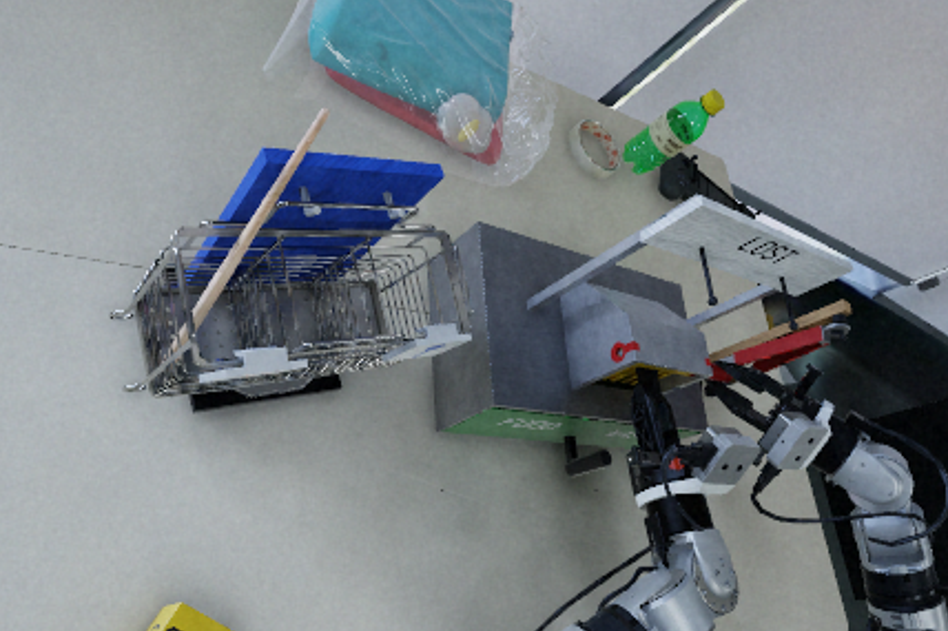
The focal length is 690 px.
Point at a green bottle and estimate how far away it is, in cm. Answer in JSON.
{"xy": [692, 114], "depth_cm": 94.5}
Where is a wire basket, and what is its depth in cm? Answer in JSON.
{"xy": [315, 319], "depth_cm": 58.0}
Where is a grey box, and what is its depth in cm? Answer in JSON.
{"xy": [521, 342], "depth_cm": 64.1}
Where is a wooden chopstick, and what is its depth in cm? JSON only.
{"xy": [242, 244], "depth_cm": 42.4}
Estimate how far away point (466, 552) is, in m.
0.643
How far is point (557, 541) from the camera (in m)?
0.714
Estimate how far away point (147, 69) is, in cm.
60.9
